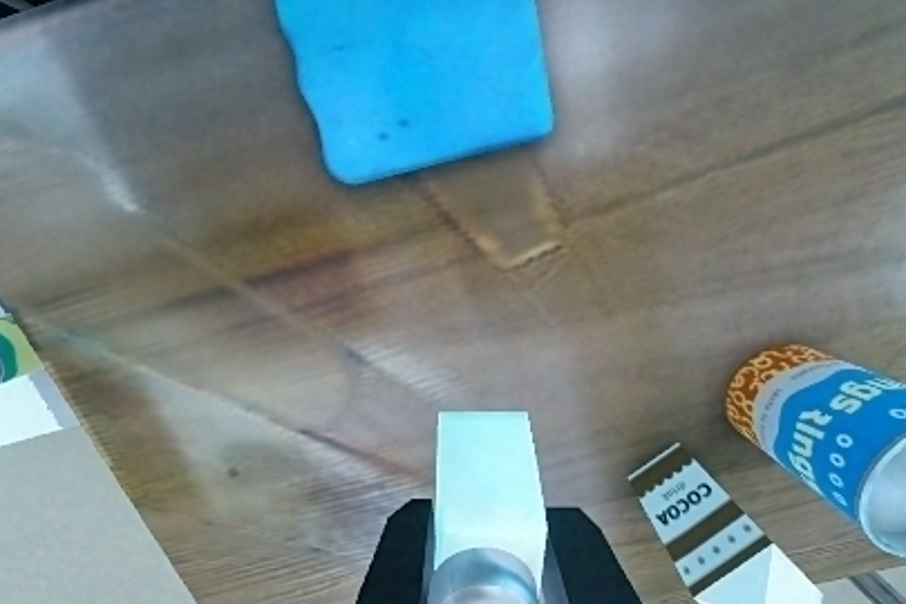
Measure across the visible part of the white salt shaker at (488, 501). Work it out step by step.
Physical size: about 3.0 cm
Edge pixels: (436, 501), (543, 503)
Size in the image = sqrt((543 - 436)^2 + (503 - 501)^2) = 107 px
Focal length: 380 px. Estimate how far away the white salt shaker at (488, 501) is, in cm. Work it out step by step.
Depth = focal length * physical size / size in the image = 380 * 3.0 / 107 = 10.7 cm
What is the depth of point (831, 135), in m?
0.190
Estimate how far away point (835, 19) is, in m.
0.177
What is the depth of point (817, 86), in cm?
18.4
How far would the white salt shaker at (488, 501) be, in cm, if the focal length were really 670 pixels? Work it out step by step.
Depth = focal length * physical size / size in the image = 670 * 3.0 / 107 = 18.8 cm
